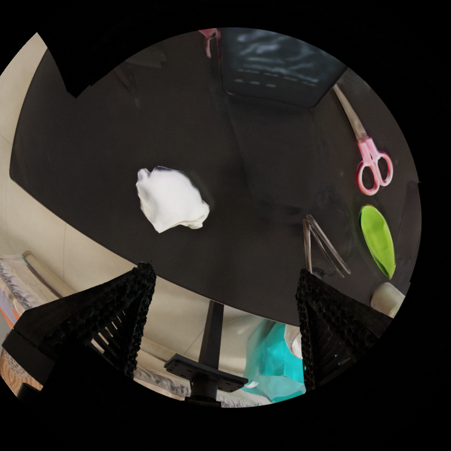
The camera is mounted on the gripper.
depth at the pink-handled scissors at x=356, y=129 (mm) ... 128
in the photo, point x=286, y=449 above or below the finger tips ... below
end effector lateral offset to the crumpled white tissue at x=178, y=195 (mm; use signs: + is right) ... -37
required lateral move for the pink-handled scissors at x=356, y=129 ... right
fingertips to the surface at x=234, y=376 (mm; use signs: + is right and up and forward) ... 20, -439, 66
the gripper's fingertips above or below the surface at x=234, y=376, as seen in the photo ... above
